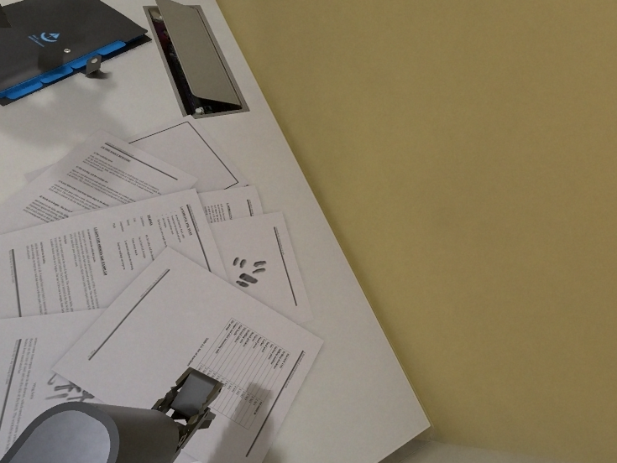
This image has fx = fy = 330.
What's the 3D distance the grey cable port lid at column 199, row 79 to the white sheet at column 64, row 189?
Approximately 34 centimeters
What's the camera's distance to the white sheet at column 64, row 189?
Approximately 59 centimeters
What depth would a depth sensor at the camera report for the grey cable port lid at column 199, row 79?
Approximately 73 centimeters
Which has the larger depth value, point column 272, row 143 or point column 153, row 330?
Point column 272, row 143
Checking: how far is point column 96, row 436 from my camera right now?
Approximately 16 centimeters
camera to point column 54, row 64 distance pls
Approximately 71 centimeters
Compared with point column 122, row 13, is point column 306, row 413 closer to the camera?
Yes
